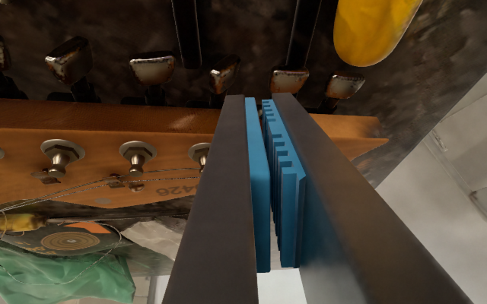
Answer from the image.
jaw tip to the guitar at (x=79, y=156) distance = 0.070 m
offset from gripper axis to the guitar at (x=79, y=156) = 0.067 m to the left, 0.015 m down
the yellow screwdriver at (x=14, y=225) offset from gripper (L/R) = 0.217 m to the left
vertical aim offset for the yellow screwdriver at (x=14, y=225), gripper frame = 0.137 m down
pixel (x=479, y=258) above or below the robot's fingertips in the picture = below
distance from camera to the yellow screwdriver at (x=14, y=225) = 0.245 m
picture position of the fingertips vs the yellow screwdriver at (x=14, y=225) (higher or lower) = higher
